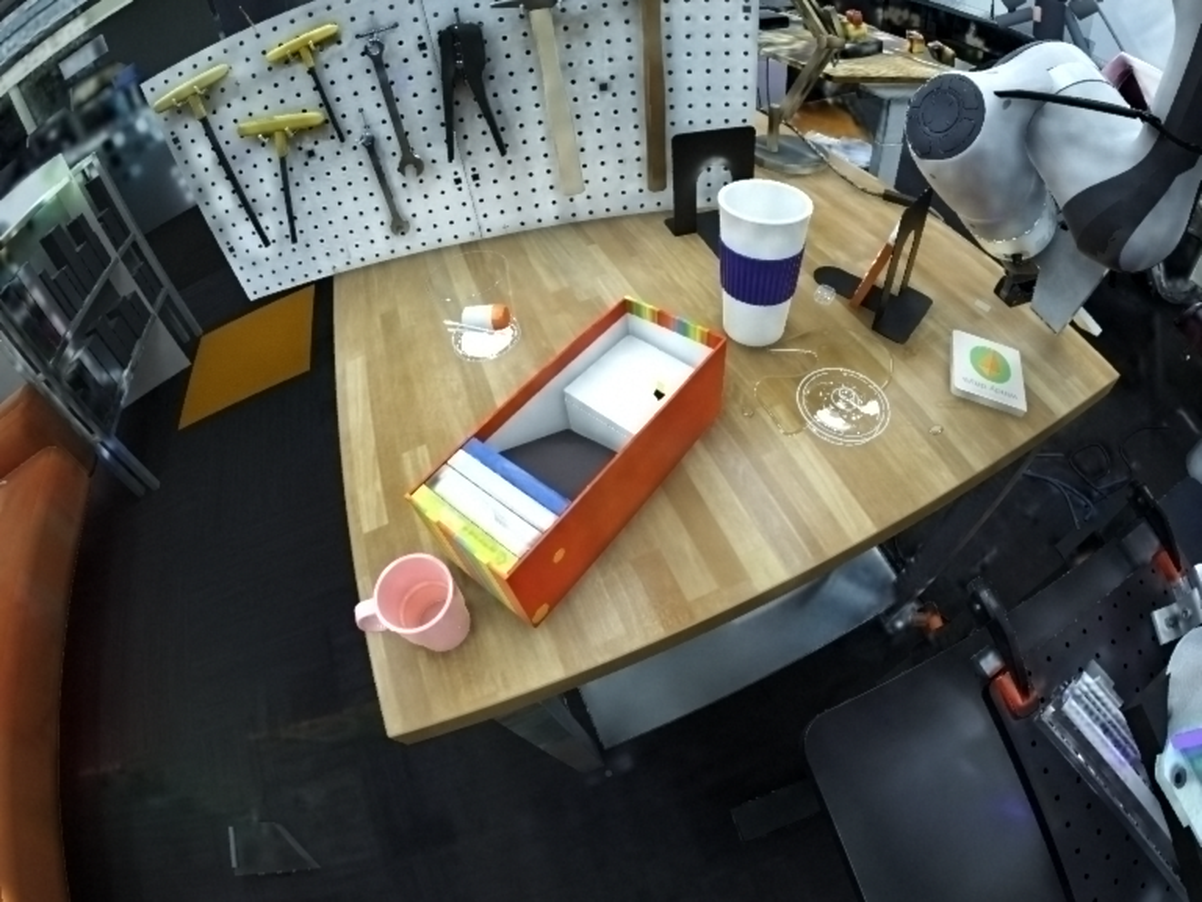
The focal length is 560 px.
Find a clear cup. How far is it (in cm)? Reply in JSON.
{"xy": [475, 321], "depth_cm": 55.1}
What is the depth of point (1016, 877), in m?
0.239
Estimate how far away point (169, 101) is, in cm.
46.7
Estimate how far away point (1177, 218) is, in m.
0.187
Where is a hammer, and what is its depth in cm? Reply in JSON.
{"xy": [553, 77], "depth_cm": 55.4}
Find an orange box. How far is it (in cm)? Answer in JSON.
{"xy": [609, 514], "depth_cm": 42.3}
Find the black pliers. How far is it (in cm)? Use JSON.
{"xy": [473, 47], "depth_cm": 53.0}
